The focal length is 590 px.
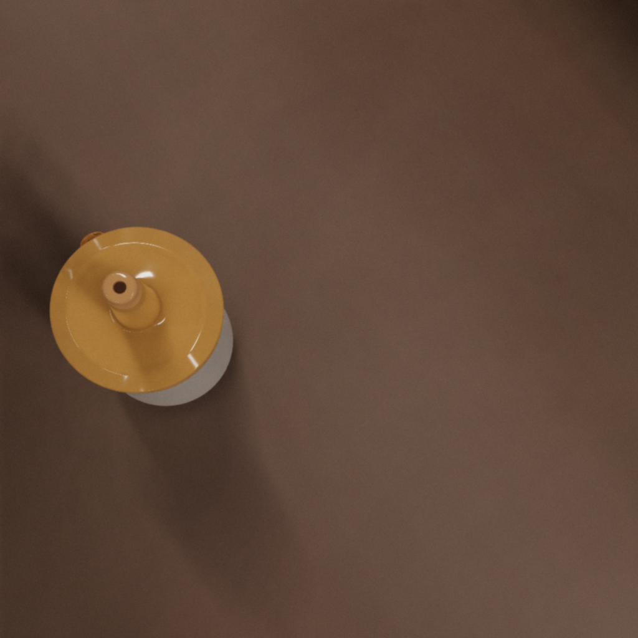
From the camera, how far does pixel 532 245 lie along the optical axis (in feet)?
1.26

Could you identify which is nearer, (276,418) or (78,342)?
(78,342)

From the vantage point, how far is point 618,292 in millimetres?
392

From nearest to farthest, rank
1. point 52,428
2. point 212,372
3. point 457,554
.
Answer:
point 212,372, point 52,428, point 457,554

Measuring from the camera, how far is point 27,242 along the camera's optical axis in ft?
1.07

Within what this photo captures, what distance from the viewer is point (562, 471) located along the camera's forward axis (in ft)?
1.22

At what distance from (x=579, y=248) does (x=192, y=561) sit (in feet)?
1.01

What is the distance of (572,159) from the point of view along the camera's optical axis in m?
0.40

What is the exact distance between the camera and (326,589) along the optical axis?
13.22 inches

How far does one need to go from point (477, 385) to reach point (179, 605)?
0.702 ft

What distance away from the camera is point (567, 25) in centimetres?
40.6

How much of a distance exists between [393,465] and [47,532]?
19.4 centimetres

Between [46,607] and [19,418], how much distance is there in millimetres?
99

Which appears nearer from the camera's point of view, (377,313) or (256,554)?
(256,554)

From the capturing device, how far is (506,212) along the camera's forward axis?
1.255ft

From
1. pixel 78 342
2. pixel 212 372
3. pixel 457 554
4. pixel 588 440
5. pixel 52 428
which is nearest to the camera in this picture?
pixel 78 342

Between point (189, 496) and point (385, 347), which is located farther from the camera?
point (385, 347)

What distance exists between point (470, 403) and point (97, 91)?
28.9cm

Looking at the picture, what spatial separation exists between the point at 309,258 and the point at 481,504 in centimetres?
18.3

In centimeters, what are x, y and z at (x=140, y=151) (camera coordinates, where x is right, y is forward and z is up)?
(-10.4, 34.2, 9.7)

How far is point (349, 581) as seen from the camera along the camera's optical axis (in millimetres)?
339

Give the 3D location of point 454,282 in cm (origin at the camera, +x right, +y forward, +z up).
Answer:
(8.5, 37.0, 2.3)

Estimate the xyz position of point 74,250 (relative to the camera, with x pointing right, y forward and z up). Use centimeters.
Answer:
(-13.7, 32.9, 3.8)
